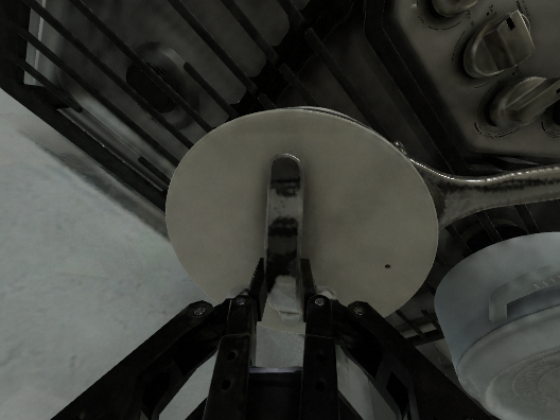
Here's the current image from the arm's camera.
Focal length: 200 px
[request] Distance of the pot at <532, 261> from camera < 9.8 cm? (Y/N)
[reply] N
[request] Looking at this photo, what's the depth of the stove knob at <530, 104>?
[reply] 17.4 cm
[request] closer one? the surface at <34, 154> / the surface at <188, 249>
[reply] the surface at <188, 249>
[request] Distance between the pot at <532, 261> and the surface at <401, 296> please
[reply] 17.6 cm
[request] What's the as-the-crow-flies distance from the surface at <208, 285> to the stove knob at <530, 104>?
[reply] 33.8 cm
